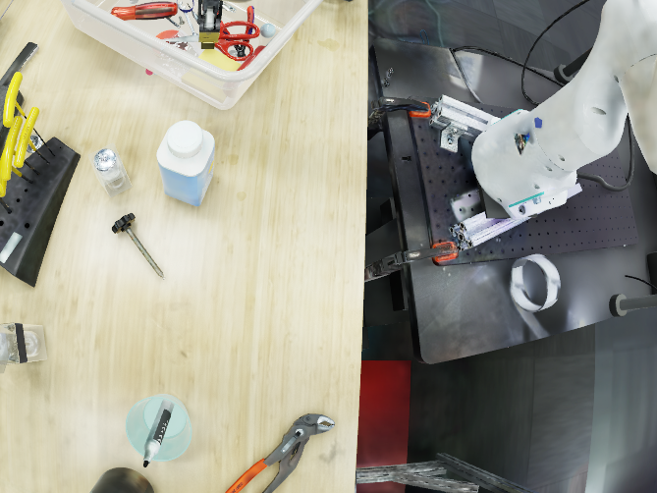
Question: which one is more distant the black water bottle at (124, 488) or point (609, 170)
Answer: point (609, 170)

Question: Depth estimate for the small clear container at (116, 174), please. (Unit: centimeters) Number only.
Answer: 46.6

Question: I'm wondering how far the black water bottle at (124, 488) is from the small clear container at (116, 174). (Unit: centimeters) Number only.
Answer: 37.7

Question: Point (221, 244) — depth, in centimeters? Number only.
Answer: 55.2

